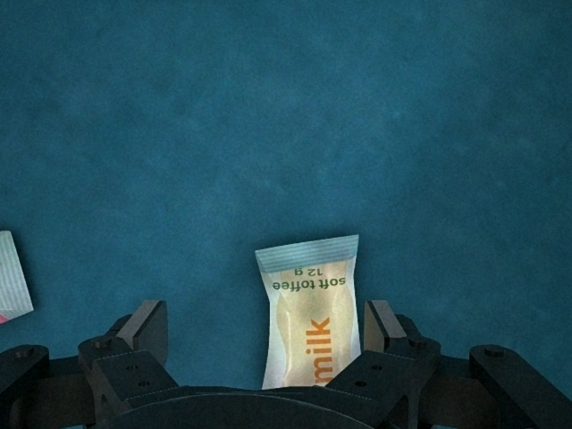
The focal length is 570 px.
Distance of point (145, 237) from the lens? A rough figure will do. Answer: About 0.24m.
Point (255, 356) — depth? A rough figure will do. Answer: Roughly 0.24m.
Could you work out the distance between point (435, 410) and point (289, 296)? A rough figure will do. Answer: Just about 0.09m.
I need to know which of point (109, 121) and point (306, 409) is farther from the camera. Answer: It's point (109, 121).
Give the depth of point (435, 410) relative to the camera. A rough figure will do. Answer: 0.15m from the camera.
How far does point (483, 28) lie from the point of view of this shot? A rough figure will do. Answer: Its depth is about 0.22m.
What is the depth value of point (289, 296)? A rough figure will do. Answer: Around 0.22m.
